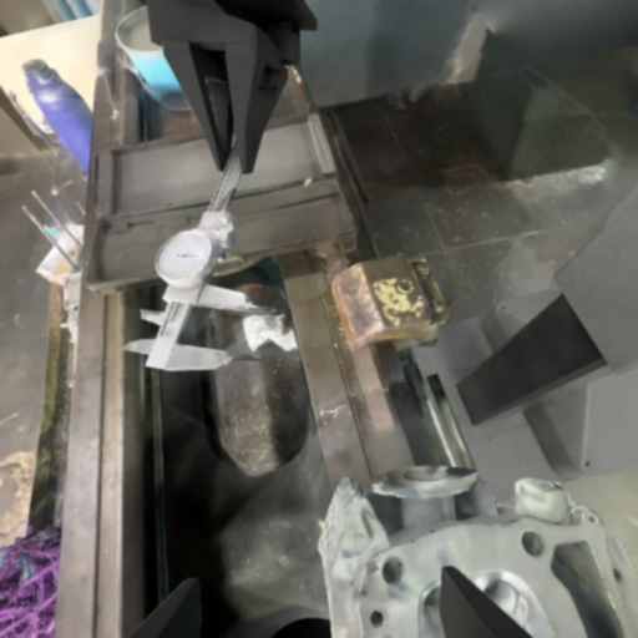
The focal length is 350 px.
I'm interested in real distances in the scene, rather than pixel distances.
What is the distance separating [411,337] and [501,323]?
0.732m

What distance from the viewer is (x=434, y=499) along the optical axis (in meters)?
0.232

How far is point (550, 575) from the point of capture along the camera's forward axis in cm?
19.1

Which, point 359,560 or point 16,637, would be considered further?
point 16,637

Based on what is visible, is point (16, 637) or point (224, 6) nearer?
point (224, 6)

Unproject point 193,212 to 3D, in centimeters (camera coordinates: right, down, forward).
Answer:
(-15.6, -13.2, 43.6)

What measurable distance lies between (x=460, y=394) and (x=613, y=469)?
0.366 meters

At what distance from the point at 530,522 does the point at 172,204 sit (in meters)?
0.464

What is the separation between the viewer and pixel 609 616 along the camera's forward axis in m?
0.187

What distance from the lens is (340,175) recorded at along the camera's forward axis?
108.3 centimetres

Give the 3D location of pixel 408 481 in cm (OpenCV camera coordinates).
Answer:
(6.1, 11.1, 23.9)

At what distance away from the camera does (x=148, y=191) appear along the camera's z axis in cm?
45.4

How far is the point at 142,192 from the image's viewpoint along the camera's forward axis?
17.87 inches

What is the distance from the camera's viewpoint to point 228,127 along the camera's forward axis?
0.873ft

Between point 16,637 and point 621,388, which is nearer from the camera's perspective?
point 16,637

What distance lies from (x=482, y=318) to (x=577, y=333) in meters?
0.597

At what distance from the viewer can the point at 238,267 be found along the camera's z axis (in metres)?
0.382
